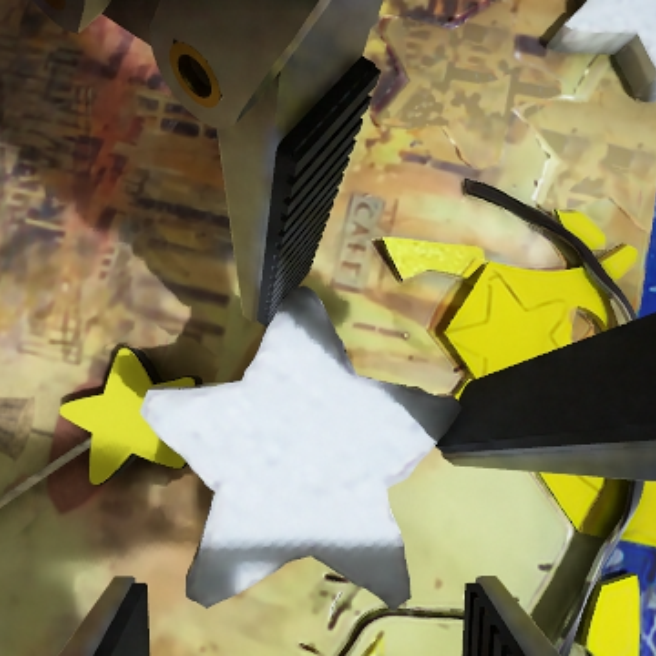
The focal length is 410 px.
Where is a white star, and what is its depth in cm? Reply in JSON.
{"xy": [307, 494], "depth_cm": 9.8}
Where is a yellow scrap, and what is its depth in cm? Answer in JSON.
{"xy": [574, 223], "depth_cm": 17.1}
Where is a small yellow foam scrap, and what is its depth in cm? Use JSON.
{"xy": [454, 263], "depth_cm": 16.9}
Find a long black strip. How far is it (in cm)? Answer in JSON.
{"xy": [485, 194], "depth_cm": 17.4}
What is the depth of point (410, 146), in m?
0.180
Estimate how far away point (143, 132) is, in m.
0.182
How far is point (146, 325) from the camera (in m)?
0.172
